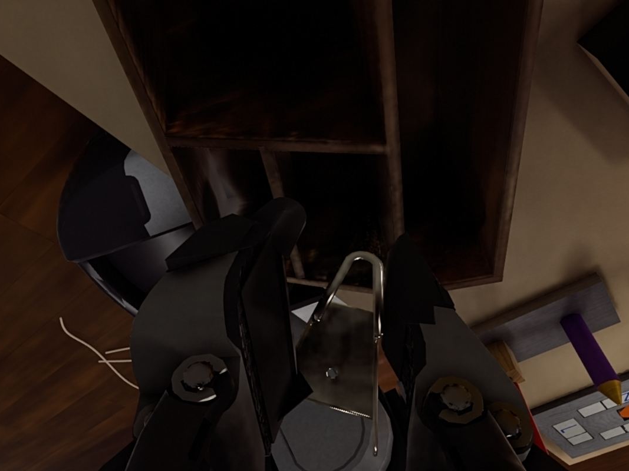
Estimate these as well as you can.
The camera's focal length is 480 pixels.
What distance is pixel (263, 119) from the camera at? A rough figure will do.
0.23 meters
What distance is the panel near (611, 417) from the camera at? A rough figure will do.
0.64 meters
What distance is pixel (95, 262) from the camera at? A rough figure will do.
1.04 meters
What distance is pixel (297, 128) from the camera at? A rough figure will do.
0.22 meters
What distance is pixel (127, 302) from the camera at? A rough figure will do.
1.12 meters
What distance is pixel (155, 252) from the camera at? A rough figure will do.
1.09 meters
